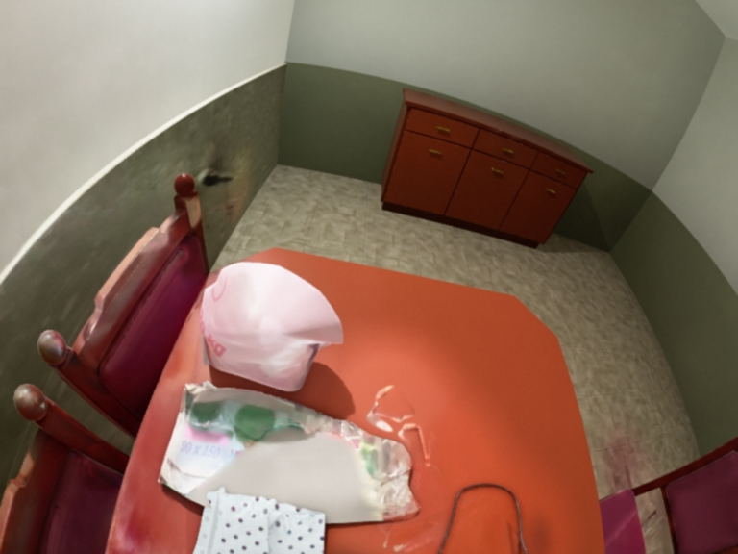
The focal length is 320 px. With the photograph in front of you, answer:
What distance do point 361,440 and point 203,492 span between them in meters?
0.268

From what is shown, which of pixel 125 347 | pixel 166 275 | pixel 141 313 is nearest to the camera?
pixel 125 347

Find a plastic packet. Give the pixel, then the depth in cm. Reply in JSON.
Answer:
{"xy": [349, 461], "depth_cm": 45.0}

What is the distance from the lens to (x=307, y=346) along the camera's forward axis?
51.9 cm

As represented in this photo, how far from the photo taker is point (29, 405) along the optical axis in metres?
0.197

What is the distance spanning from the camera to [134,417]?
45.5cm

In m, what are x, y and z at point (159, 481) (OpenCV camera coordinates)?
(-0.319, 0.312, 0.349)

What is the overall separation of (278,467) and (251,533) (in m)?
0.116

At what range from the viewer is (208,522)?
33.1 centimetres

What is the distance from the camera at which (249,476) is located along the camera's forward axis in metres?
0.398

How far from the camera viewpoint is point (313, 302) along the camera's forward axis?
1.575 feet

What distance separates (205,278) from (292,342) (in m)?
0.356

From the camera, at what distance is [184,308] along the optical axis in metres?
0.587

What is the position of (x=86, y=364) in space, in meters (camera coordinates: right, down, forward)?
(-0.417, 0.129, 0.335)

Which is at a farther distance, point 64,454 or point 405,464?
point 405,464

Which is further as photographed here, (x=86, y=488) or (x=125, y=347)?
(x=125, y=347)

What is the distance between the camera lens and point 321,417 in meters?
0.497

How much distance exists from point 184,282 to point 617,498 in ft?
5.249
